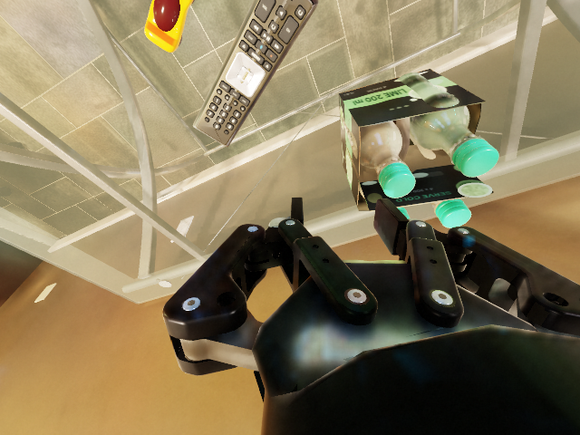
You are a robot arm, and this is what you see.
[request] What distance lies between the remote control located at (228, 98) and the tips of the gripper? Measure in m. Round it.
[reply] 0.20 m.
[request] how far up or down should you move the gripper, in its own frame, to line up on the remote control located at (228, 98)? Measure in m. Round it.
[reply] Up by 0.07 m.
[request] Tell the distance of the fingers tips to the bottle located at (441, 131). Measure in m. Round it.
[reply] 0.13 m.
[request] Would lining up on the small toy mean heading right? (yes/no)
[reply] No.
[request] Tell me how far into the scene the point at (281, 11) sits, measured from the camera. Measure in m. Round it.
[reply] 0.22 m.
